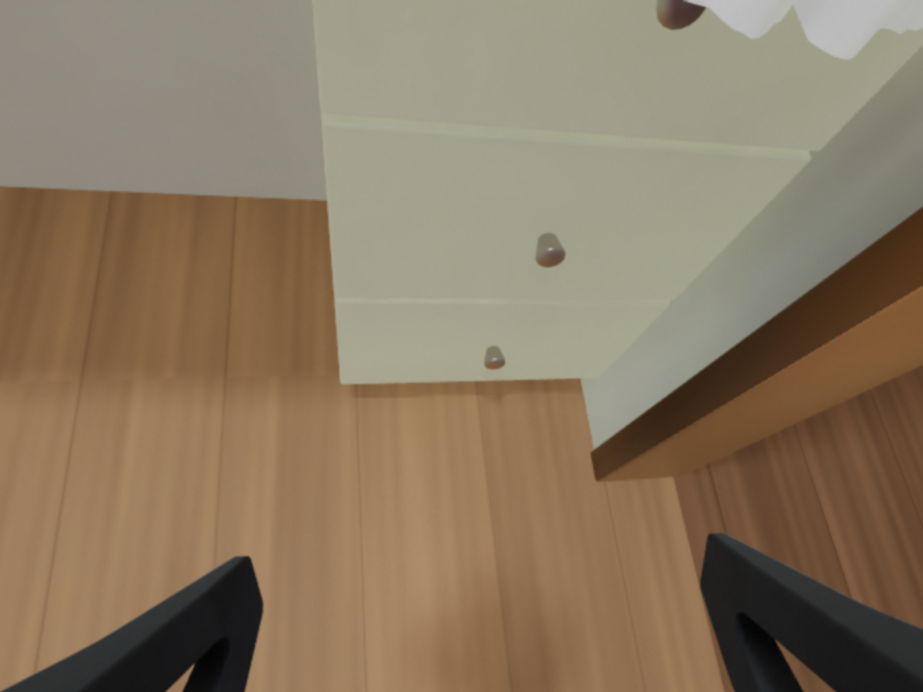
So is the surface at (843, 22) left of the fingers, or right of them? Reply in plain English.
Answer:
Right, that's it.
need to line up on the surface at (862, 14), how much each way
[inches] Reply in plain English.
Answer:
Correction is 6.0 inches right and 4.7 inches up.
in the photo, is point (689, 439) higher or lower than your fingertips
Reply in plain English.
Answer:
Point (689, 439) is higher in the photo.
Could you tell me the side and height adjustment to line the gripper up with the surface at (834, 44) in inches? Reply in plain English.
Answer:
5.9 inches right and 4.4 inches up should do it.
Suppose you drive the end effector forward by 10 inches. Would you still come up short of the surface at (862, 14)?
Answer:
no
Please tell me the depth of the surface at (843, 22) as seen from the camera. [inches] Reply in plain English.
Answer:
Depth: 8.8 inches.
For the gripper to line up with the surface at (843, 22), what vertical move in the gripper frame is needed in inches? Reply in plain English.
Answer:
That's 4.7 inches up, gripper frame.
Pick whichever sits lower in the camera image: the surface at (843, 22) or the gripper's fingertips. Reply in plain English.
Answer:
The gripper's fingertips are lower in the camera image.
